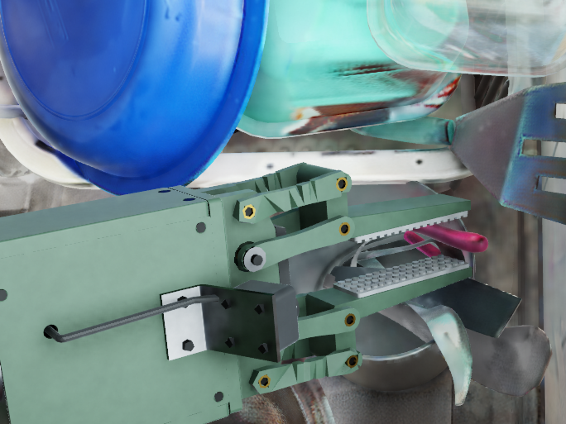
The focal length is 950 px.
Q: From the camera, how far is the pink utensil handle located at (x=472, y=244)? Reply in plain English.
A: That's 46.5 cm.
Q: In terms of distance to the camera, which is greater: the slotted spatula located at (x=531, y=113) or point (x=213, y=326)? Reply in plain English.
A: Looks like the slotted spatula located at (x=531, y=113).
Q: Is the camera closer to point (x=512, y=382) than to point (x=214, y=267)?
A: no
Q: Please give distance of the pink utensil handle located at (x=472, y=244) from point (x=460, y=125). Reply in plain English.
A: About 6.9 cm.
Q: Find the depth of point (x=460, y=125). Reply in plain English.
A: Its depth is about 49.6 cm.
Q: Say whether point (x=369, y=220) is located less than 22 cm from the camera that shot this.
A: no
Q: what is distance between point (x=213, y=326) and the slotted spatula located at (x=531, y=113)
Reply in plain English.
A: The distance is about 19.4 cm.
